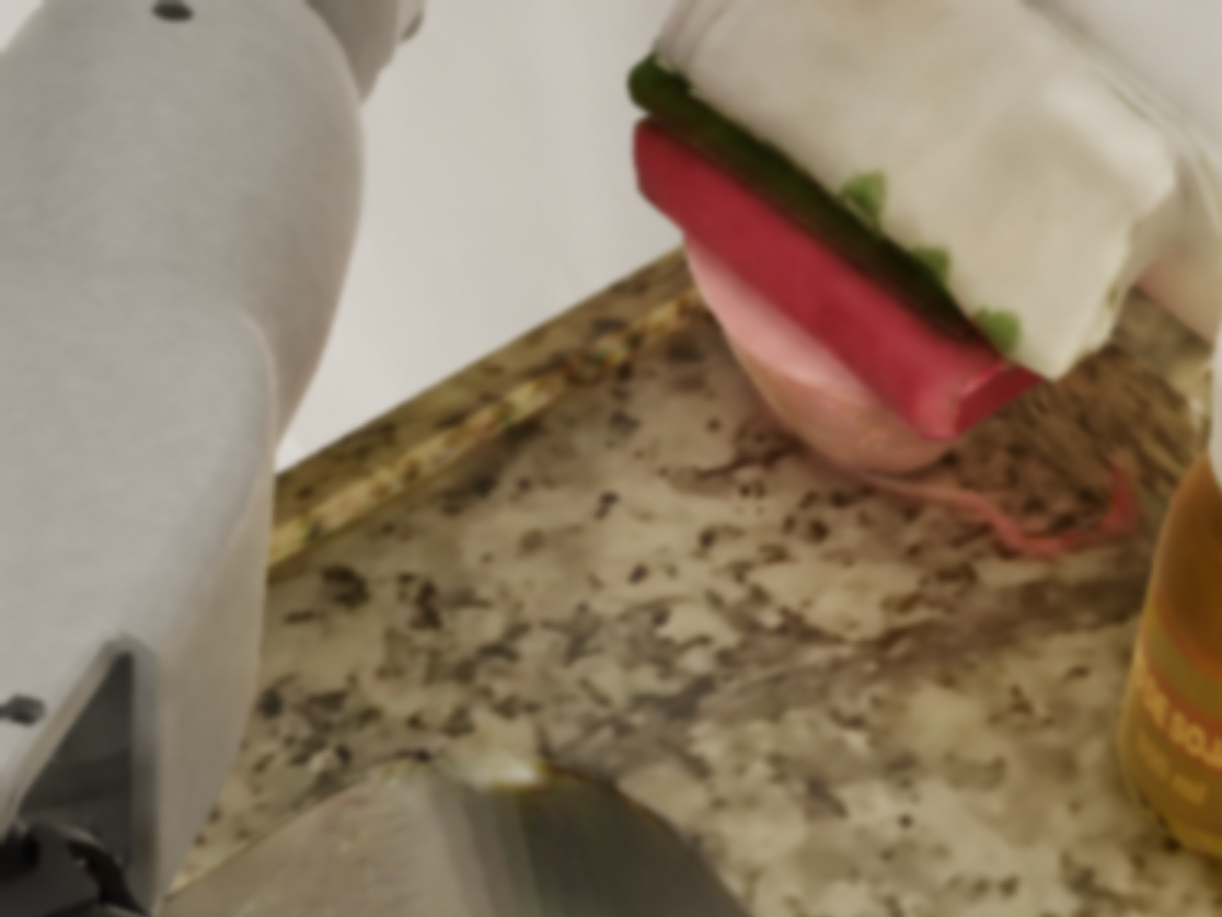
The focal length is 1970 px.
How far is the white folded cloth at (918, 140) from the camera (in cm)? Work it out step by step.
True size ~ 7.9 cm
Edges: (856, 213), (1028, 13)
Size in pixels = sqrt((1028 - 856)**2 + (213 - 13)**2) = 264 px
Distance from the camera = focal length * true size / size in pixels = 1970 * 7.9 / 264 = 59.0 cm
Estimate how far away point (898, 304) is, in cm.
57.4
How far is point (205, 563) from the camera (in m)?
0.386
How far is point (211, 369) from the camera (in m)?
0.425
